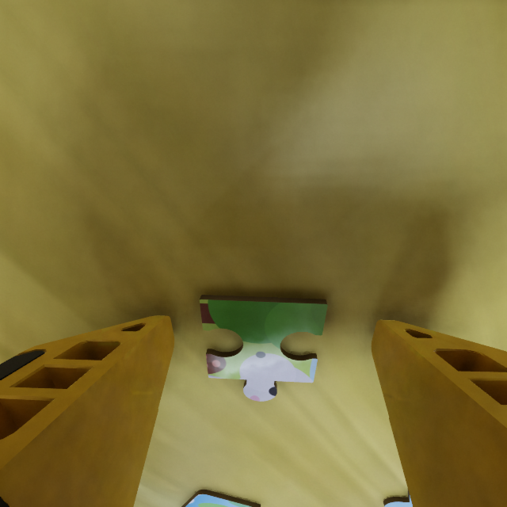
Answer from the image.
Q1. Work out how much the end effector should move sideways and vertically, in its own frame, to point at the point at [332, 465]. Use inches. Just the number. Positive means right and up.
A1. 1.4, -4.2

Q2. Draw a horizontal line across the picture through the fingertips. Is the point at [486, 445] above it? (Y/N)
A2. N.

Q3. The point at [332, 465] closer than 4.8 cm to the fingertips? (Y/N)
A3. N.

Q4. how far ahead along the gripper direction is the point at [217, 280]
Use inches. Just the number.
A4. 0.2

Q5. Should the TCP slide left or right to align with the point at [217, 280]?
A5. left

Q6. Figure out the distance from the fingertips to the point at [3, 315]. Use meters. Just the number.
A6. 0.099

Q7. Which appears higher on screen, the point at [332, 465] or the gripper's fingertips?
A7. The gripper's fingertips.

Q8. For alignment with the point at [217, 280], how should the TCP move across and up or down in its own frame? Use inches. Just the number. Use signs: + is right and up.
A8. -0.7, 0.6

